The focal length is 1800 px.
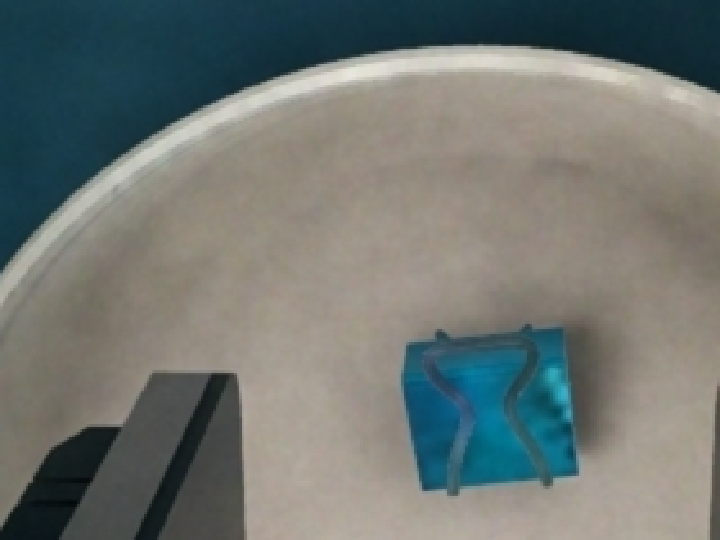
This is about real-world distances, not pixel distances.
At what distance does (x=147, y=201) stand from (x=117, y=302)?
2.0cm

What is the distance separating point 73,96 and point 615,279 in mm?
72

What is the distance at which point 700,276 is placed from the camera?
220mm

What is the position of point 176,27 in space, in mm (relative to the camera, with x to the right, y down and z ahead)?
(-23, -30, 227)

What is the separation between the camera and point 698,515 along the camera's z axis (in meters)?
0.231

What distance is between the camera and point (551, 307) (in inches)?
8.94

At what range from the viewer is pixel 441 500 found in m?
0.238

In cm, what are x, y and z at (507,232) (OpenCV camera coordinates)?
(1.8, -0.5, 22.2)

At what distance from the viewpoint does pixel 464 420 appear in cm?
21.9

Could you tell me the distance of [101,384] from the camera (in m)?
0.216

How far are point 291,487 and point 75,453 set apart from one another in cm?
9.1

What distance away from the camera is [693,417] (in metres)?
0.228

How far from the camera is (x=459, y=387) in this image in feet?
0.713

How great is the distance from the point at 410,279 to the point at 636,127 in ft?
0.127
